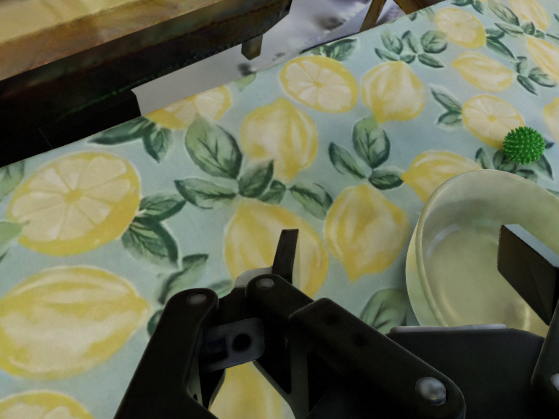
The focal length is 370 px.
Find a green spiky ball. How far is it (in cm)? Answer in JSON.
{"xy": [517, 142], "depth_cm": 35.5}
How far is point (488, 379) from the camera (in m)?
0.078
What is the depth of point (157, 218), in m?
0.260
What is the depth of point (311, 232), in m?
0.284
